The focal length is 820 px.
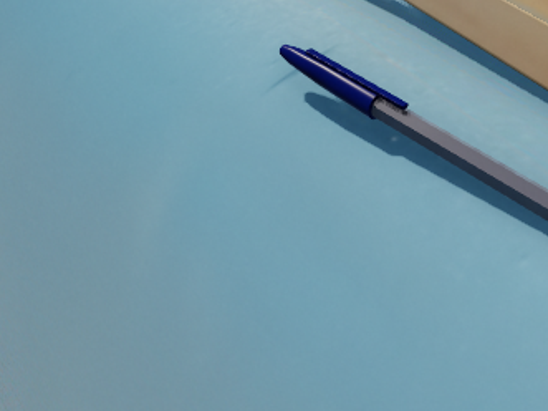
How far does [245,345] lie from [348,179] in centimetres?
6.6

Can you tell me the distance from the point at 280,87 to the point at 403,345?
0.123 metres

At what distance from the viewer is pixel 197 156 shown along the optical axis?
0.314m

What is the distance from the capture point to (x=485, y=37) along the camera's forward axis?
0.994 ft

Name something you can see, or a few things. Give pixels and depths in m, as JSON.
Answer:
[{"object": "pen", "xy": [313, 62], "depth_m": 0.293}]

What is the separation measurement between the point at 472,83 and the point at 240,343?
12.5cm

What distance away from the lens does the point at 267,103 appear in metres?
0.313

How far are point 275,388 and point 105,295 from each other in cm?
10.9

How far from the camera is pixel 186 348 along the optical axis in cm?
29.6

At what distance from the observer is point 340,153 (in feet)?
0.937

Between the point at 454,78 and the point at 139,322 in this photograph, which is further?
the point at 139,322

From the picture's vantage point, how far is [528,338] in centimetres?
22.1

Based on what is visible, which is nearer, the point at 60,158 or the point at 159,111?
the point at 159,111

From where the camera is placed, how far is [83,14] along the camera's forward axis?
0.407 metres

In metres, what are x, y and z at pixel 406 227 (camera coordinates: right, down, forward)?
(0.042, 0.007, 0.257)

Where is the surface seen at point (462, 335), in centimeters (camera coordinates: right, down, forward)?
(5.4, 3.7, 22.9)

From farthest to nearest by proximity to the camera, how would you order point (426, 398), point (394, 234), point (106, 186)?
point (106, 186), point (394, 234), point (426, 398)

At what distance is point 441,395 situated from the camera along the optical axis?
224mm
